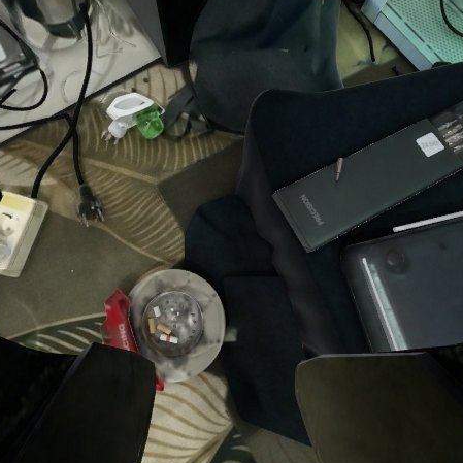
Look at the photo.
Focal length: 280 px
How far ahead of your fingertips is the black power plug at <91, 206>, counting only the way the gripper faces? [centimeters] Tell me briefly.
Estimated 33.4 cm.
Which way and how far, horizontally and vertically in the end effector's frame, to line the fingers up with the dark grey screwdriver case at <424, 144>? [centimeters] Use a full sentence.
It's 18.8 cm right and 7.0 cm up in the gripper's frame.
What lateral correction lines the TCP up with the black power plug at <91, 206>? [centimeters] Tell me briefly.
17.8 cm left.
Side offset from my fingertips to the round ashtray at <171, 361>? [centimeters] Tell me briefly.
5.1 cm left or so.
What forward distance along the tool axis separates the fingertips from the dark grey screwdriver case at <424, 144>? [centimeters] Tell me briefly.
18.1 cm along the approach axis.
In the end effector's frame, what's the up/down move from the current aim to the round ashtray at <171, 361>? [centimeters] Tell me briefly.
The round ashtray at <171, 361> is 20.0 cm down.
